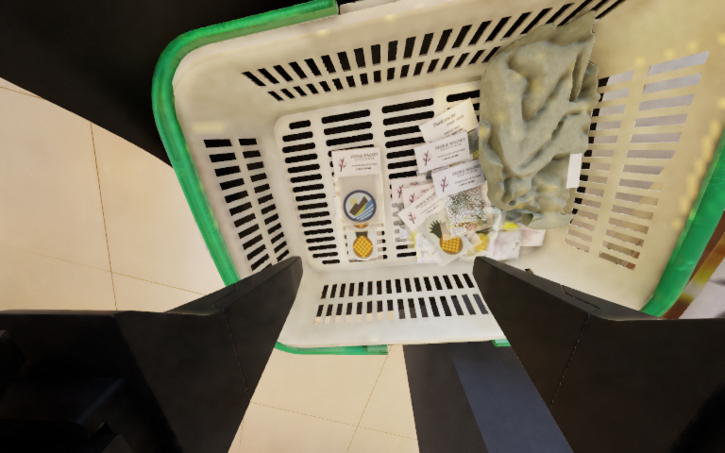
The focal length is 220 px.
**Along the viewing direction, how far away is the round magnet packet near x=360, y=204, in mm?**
284 mm

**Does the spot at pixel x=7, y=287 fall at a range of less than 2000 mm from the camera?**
yep

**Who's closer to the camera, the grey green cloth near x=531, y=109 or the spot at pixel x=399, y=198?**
the grey green cloth near x=531, y=109

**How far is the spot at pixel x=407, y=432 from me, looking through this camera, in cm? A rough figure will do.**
113 cm

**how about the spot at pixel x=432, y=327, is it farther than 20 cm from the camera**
yep

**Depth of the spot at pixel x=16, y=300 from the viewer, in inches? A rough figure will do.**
37 in

